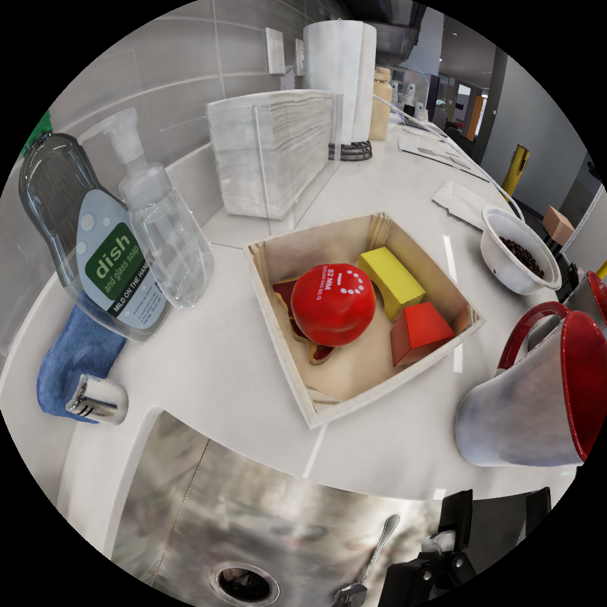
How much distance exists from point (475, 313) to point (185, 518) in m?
0.447

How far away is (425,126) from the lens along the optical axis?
0.324 m

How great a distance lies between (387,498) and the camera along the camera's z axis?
215mm

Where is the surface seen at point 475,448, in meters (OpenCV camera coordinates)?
(0.122, 0.103, 0.100)

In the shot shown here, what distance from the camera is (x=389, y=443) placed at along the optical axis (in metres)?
0.132

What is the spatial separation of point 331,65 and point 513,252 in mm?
438

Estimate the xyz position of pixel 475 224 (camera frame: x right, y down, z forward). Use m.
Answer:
(0.288, -0.132, 0.276)

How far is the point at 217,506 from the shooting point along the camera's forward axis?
0.699ft

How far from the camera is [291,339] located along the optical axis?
17.7cm

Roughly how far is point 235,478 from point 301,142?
18.89 inches

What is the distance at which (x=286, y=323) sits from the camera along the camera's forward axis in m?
0.186

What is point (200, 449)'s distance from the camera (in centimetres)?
24.9

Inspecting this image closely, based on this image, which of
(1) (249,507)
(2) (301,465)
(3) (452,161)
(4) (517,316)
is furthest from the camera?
(3) (452,161)

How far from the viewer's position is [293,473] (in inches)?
4.84

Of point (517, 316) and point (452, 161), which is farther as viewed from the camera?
point (452, 161)

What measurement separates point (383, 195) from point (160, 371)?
38.5cm

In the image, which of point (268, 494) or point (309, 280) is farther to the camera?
point (268, 494)
